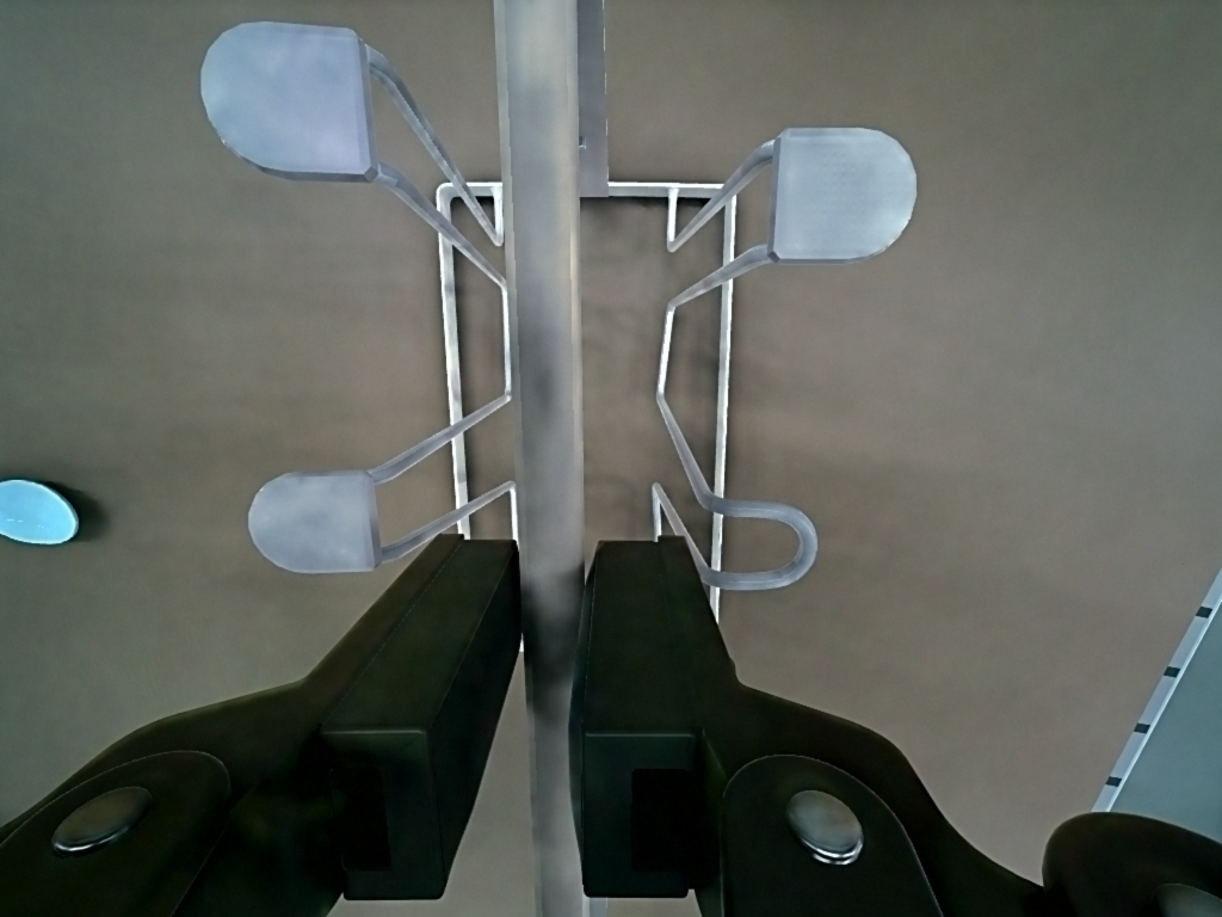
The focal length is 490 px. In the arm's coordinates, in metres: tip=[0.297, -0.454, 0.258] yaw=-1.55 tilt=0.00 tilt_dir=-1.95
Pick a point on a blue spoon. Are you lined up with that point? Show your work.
Blue spoon: pixel (38, 504)
Spot straight below the gripper: (590, 435)
Offset right in the image ≈ -0.289 m
Offset up in the image ≈ -0.037 m
Image right, in the arm's axes = (cos(yaw), sin(yaw)) = (cos(-1.55), sin(-1.55)) = (0.021, -1.000)
Image up, in the arm's axes = (-sin(yaw), cos(yaw)) = (1.000, 0.021)
Move = offset right × image right + offset up × image up = -0.289 × (0.021, -1.000) + (-0.037) × (1.000, 0.021) = (-0.043, 0.288) m
Target = tip + move = (0.297, -0.454) + (-0.043, 0.288) = (0.254, -0.166) m
Distance to move = √((-0.043)² + 0.288²) = 0.291 m
Lined up (within 0.02 m)? 0.291 ≥ 0.02, so no
